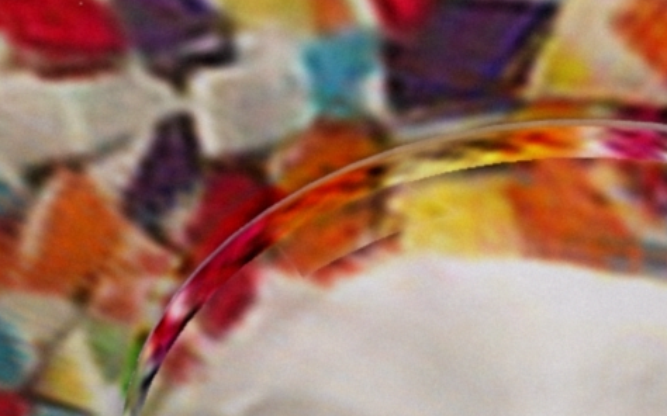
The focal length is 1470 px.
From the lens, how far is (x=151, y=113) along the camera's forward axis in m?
0.137

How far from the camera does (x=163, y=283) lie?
0.149 metres

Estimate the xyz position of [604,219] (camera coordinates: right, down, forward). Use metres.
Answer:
(0.025, 0.001, 0.133)

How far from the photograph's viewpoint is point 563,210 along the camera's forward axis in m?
0.133

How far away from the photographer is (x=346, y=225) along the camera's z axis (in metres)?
0.137

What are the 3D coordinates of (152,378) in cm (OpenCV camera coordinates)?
(-1.8, 1.7, 15.1)

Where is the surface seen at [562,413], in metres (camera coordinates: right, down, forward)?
(0.023, 0.021, 0.148)

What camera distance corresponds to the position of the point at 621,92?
131mm

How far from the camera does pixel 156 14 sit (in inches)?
5.14

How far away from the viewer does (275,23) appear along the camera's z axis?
5.12 inches

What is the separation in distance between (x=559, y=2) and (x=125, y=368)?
0.062 meters

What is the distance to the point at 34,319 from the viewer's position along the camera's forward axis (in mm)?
154

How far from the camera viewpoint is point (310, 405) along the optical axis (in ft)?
0.490
